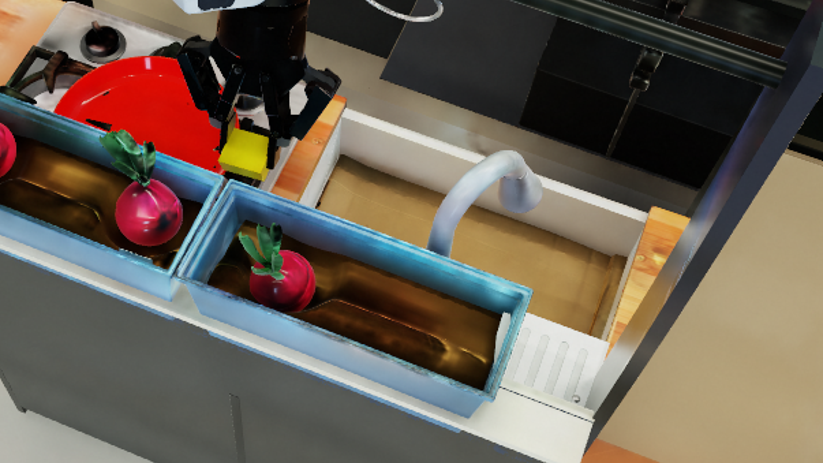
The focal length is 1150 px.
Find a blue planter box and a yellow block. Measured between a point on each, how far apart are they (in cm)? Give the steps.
Blue planter box: at (371, 282), depth ≈ 93.4 cm
Yellow block: at (251, 161), depth ≈ 101.8 cm
Difference across the image ≈ 14.6 cm
Depth difference = 101.8 − 93.4 = 8.4 cm
Distance = √(difference across the image² + depth difference²) = √(14.6² + 8.4²) = 16.8 cm
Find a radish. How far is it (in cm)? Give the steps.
Location: (281, 283)
Opposite edges: (251, 273), (308, 261)
Apparent size = √((308 − 251)² + (273 − 261)²) = 58 px
Actual size ≈ 4.7 cm
Depth = focal length × actual size / apparent size = 1150 × 4.7 / 58 = 93.2 cm
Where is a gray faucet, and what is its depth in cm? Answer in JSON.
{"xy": [517, 176], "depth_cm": 93.1}
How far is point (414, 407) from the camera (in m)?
0.93
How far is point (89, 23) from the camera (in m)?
1.22
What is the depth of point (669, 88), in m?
1.72
